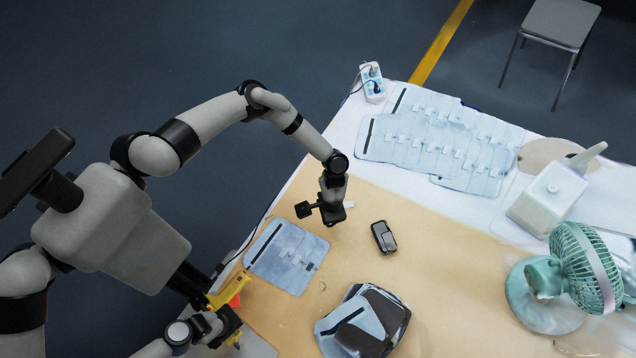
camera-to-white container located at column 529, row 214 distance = 1.3 m
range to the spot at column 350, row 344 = 1.2 m
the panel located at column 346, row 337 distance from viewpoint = 1.2 m
